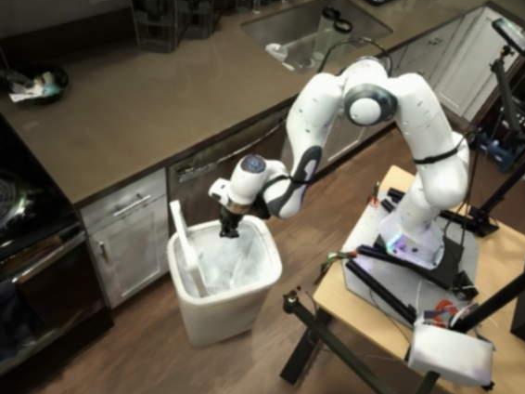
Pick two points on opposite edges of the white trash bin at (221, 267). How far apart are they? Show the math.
Physical span ≈ 39.1 cm
Edge pixels: (172, 277), (277, 250)
Apparent span = √((277 - 172)² + (277 - 250)²) = 108 px
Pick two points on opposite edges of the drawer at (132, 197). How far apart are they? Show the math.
Physical span ≈ 29.2 cm
Edge pixels: (82, 223), (165, 181)
Apparent span = √((165 - 82)² + (223 - 181)²) = 93 px
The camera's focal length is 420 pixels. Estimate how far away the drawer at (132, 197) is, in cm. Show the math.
Depth = focal length · physical span / apparent span = 420 · 29.2 / 93 = 131.9 cm
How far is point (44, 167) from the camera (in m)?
1.236
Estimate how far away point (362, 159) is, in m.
2.856
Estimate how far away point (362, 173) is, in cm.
277.5
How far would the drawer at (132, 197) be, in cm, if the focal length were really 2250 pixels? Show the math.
Depth = focal length · physical span / apparent span = 2250 · 29.2 / 93 = 706.5 cm
